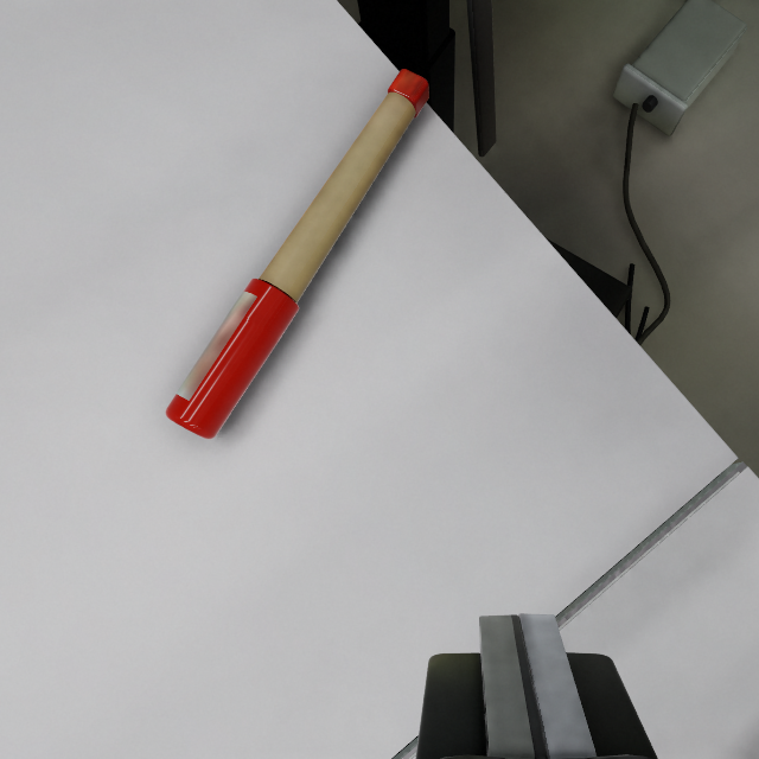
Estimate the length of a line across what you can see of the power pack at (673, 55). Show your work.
Actual size ≈ 10.9 cm
Opposite edges: (653, 40), (709, 82)
Apparent size = √((709 - 653)² + (82 - 40)²) = 70 px
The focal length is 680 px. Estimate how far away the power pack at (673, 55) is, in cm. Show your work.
Depth = focal length × actual size / apparent size = 680 × 10.9 / 70 = 105.9 cm
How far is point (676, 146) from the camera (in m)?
1.046
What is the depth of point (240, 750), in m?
0.185
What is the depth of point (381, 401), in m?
0.206
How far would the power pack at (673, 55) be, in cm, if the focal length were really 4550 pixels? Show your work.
Depth = focal length × actual size / apparent size = 4550 × 10.9 / 70 = 708.5 cm
